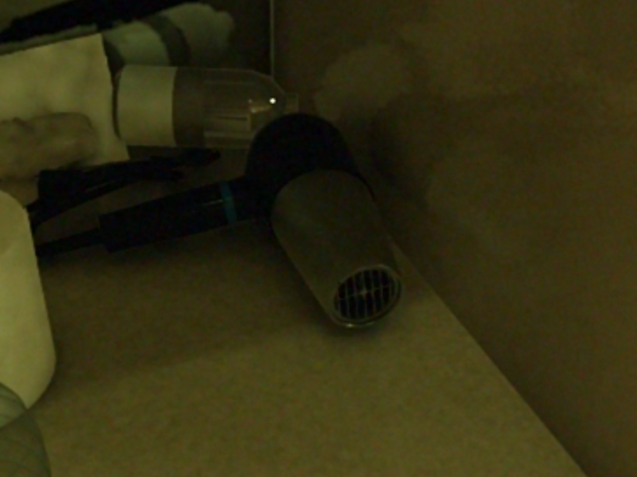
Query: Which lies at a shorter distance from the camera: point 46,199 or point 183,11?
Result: Weighing point 46,199 against point 183,11 for camera distance, the nearer is point 46,199.
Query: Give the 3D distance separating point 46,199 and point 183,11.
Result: Between point 46,199 and point 183,11, the distance is 20.9 cm.
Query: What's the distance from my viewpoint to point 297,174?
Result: Point 297,174 is at a depth of 65.9 cm.
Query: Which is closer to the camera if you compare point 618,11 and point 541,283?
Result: Checking point 618,11 against point 541,283, the one with less depth is point 618,11.
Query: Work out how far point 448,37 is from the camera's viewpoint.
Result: The camera is separated from point 448,37 by 57.8 cm.
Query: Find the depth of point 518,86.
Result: The distance from the camera to point 518,86 is 52.0 cm.
